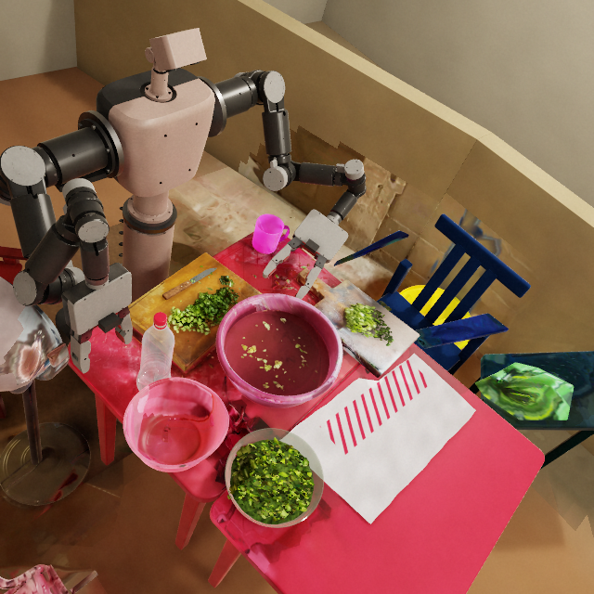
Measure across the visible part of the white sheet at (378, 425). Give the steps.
True size ≈ 30.7 cm
Edge pixels: (342, 391), (424, 468)
Size in pixels = √((424 - 342)² + (468 - 391)²) = 112 px
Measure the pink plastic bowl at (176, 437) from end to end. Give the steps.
True size ≈ 24.2 cm
Edge pixels: (140, 457), (209, 388)
Size in pixels = √((209 - 140)² + (457 - 388)²) = 98 px
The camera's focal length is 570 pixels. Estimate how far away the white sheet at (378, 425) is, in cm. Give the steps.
Depth = focal length × true size / size in pixels = 570 × 30.7 / 112 = 156.2 cm
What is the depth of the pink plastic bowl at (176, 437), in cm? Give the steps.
Depth = focal length × true size / size in pixels = 570 × 24.2 / 98 = 140.8 cm
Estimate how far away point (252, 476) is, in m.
1.378
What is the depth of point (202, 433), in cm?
145.3
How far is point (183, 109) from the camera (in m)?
1.420
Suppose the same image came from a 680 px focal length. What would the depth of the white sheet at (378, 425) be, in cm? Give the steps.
Depth = focal length × true size / size in pixels = 680 × 30.7 / 112 = 186.4 cm
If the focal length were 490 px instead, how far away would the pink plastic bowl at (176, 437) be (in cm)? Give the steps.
Depth = focal length × true size / size in pixels = 490 × 24.2 / 98 = 121.0 cm
